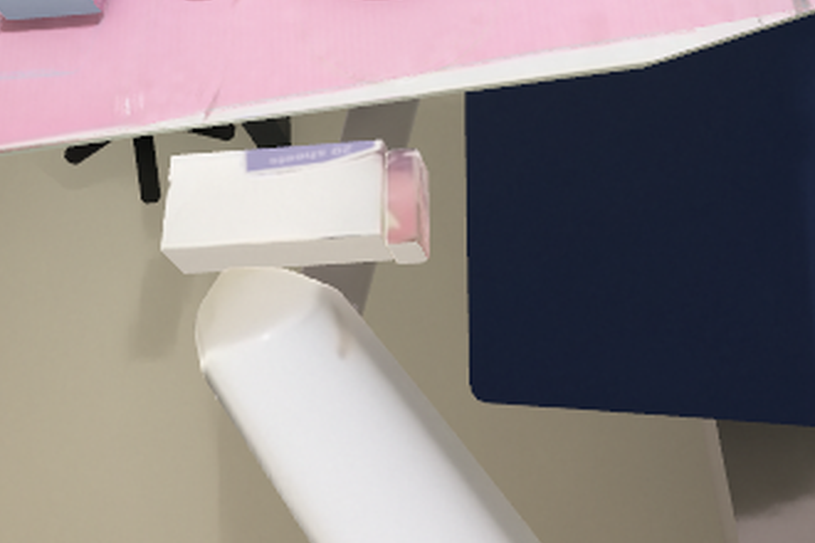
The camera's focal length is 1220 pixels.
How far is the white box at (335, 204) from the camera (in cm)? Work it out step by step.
Real size ≈ 10.7 cm
Endpoints: (165, 212), (429, 200)
Apparent size = √((429 - 165)² + (212 - 200)²) = 264 px
Depth = focal length · real size / apparent size = 1220 · 10.7 / 264 = 49.4 cm
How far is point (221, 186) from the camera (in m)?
0.50
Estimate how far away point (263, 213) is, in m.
0.49
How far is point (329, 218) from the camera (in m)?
0.49
